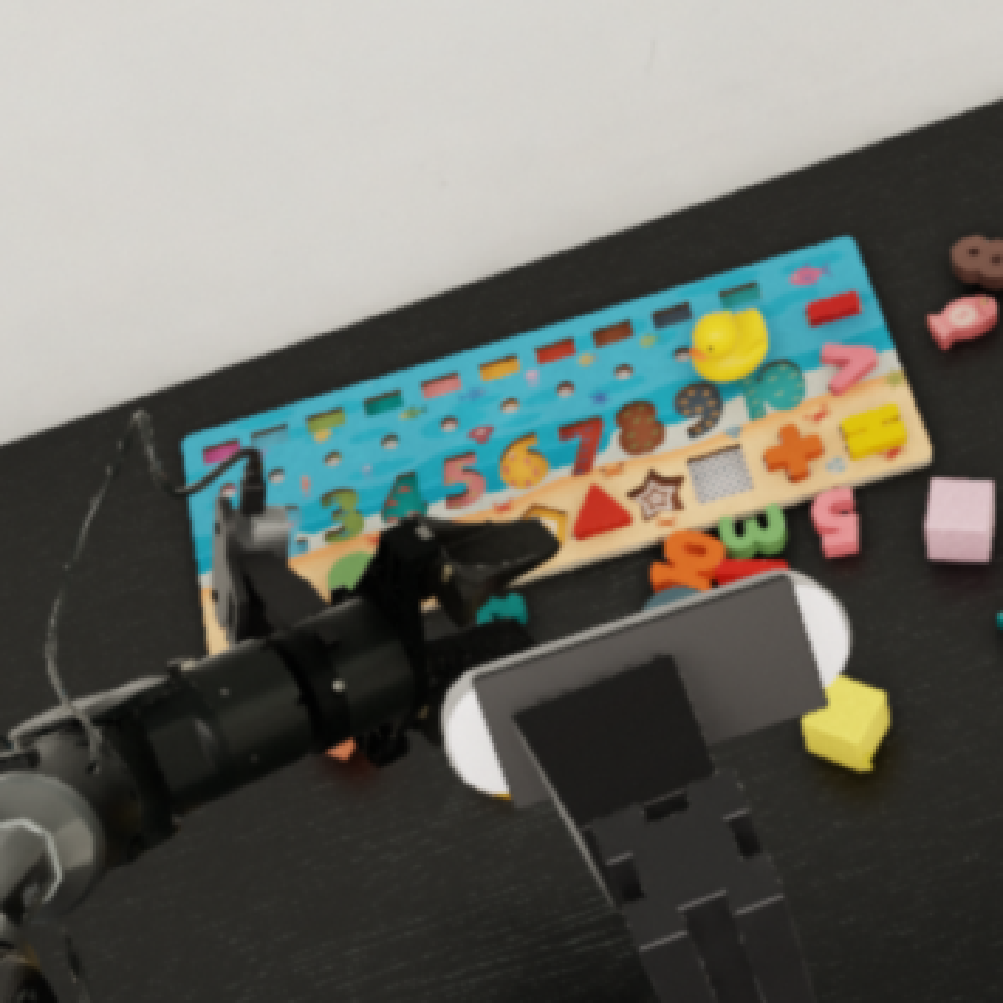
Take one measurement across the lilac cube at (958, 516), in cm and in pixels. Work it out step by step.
Real size ≈ 4.6 cm
Edges: (956, 561), (961, 480)
Size in pixels = √((961 − 956)² + (561 − 480)²) = 81 px
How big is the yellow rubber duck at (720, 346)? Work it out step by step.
Real size ≈ 4.8 cm
Edges: (689, 349), (768, 342)
Size in pixels = √((768 − 689)² + (349 − 342)²) = 79 px
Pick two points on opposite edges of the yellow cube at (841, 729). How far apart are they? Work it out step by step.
Real size ≈ 4.6 cm
Edges: (830, 759), (861, 683)
Size in pixels = √((861 − 830)² + (759 − 683)²) = 82 px
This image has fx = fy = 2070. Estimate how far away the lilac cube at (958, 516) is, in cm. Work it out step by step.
Distance = focal length × real size / size in pixels = 2070 × 4.6 / 81 = 117.6 cm
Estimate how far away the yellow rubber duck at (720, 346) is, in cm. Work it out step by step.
Distance = focal length × real size / size in pixels = 2070 × 4.8 / 79 = 125.8 cm
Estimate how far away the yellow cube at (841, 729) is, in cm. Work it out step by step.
Distance = focal length × real size / size in pixels = 2070 × 4.6 / 82 = 116.1 cm
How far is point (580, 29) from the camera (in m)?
1.219
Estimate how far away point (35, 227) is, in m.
1.249
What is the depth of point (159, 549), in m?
1.299
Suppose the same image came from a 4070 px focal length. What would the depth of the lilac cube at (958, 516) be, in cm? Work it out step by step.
Distance = focal length × real size / size in pixels = 4070 × 4.6 / 81 = 231.1 cm
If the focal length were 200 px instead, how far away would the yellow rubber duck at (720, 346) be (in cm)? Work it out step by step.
Distance = focal length × real size / size in pixels = 200 × 4.8 / 79 = 12.2 cm
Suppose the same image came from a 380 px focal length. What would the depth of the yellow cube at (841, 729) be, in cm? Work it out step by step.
Distance = focal length × real size / size in pixels = 380 × 4.6 / 82 = 21.3 cm
